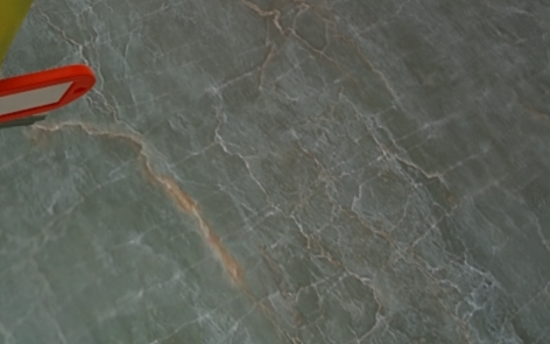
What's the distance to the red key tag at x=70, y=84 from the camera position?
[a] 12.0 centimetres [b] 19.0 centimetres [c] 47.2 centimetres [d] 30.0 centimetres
[b] 19.0 centimetres
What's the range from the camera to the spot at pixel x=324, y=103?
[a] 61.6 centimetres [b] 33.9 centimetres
[b] 33.9 centimetres
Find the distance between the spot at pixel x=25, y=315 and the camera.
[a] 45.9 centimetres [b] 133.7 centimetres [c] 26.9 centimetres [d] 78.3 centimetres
[c] 26.9 centimetres
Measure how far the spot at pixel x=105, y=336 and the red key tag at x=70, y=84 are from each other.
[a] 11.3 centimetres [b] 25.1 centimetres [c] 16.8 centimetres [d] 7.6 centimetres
[a] 11.3 centimetres
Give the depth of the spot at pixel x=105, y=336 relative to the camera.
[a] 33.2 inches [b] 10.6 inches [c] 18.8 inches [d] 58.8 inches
[b] 10.6 inches
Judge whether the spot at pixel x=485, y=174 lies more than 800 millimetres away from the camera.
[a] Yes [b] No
[b] No
